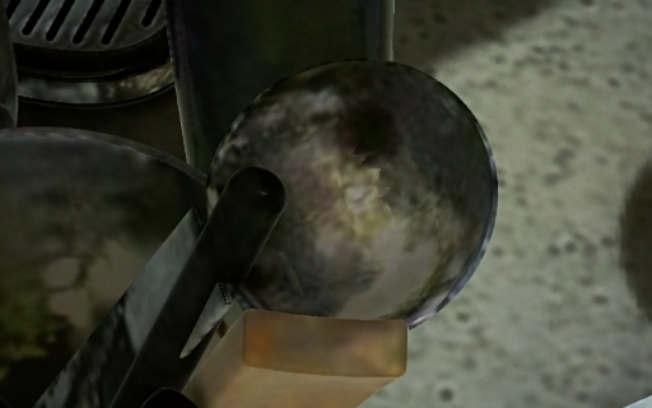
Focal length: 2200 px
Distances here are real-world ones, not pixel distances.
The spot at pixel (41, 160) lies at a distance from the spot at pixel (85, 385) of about 5.2 cm.
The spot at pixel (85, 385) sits 48.4 cm from the camera.
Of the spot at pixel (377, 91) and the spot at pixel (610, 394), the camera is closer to the spot at pixel (377, 91).
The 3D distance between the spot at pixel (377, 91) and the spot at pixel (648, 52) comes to 26.8 cm.
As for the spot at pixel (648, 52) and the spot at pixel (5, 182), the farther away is the spot at pixel (648, 52).
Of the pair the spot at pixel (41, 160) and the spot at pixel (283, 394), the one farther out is the spot at pixel (41, 160).
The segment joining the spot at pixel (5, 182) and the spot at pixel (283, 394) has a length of 15.2 cm.
